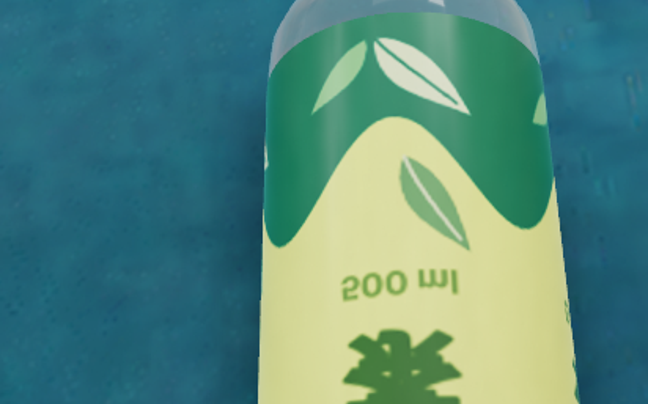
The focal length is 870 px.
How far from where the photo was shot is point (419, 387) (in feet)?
0.492

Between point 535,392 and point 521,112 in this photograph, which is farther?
point 521,112

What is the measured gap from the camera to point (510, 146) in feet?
0.579

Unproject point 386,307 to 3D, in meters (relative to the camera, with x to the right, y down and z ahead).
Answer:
(0.011, 0.019, 0.157)

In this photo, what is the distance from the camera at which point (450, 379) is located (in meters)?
0.151

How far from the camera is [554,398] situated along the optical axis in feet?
0.519

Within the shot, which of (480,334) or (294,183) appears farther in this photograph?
(294,183)

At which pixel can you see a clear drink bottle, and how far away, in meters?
(423,257), 0.160 meters

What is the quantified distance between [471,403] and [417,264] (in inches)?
1.06

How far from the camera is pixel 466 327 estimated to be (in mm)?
155

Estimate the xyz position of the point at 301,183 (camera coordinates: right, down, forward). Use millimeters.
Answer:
(-5, -4, 179)

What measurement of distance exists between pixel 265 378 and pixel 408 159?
0.170ft

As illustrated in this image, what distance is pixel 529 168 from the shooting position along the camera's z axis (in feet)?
0.584

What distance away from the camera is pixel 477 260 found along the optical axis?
0.161 metres

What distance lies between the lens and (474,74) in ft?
0.589

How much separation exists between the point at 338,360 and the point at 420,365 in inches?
0.60

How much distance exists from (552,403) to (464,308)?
0.95 inches
